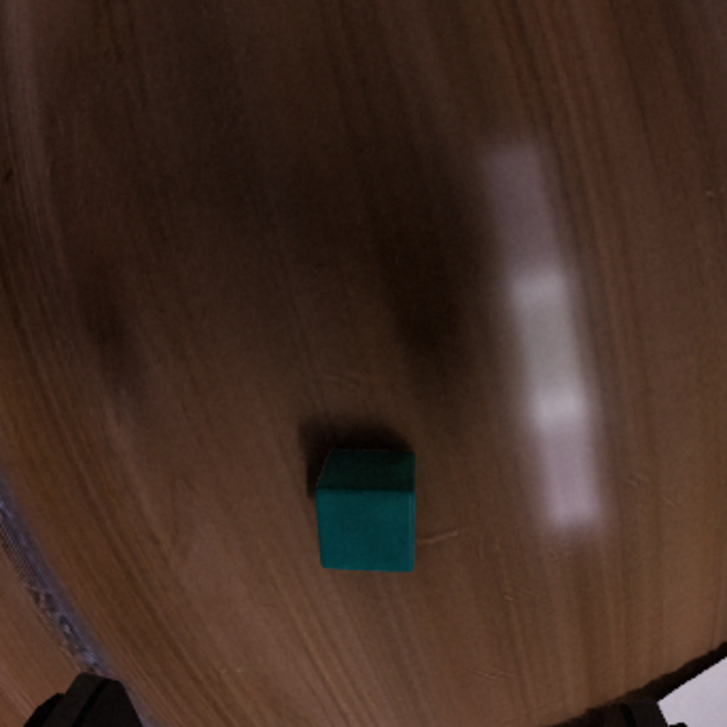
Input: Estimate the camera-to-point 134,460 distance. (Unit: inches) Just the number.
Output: 7
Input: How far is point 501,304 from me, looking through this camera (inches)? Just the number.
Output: 6
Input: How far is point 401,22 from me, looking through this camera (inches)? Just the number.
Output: 5
